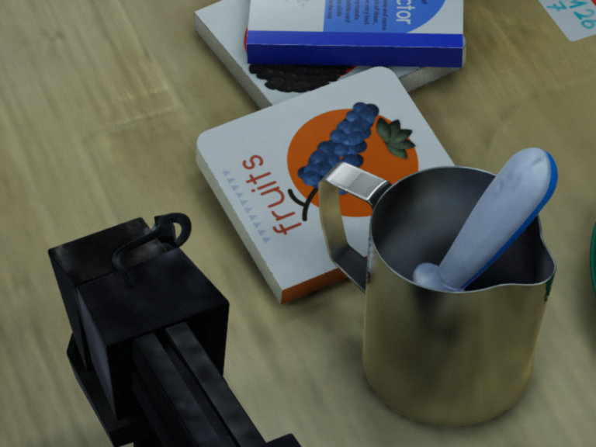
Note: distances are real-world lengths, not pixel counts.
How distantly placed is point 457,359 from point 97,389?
146 mm

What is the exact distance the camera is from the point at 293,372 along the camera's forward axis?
100.6 centimetres

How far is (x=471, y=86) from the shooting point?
3.675 ft

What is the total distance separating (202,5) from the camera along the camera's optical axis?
116.0 cm

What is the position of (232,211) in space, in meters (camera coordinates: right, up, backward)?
(-0.029, 0.005, -1.046)

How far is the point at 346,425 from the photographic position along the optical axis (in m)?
0.99

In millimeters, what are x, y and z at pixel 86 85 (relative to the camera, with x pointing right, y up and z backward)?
(-100, 65, -1124)

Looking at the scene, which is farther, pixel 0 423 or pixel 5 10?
pixel 5 10

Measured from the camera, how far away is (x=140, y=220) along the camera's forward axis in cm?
91.2

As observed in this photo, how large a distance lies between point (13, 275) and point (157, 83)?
0.435 feet

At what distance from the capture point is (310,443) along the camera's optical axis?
981 millimetres

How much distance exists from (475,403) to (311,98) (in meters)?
0.18

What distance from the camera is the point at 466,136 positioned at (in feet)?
3.60

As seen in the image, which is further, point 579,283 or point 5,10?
point 5,10

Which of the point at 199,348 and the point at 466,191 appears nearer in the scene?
the point at 199,348

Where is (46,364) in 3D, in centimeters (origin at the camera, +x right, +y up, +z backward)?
(-10.7, -6.0, -101.1)

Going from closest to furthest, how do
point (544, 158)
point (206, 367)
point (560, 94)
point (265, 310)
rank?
point (206, 367) → point (544, 158) → point (265, 310) → point (560, 94)

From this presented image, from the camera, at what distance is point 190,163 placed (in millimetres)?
1089

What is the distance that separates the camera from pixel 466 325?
36.89 inches

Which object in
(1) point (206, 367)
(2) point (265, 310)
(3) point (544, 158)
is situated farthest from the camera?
(2) point (265, 310)

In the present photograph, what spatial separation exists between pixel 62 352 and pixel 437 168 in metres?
0.18

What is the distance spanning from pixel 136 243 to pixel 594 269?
0.22 meters

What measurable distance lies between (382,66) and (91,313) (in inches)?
11.35
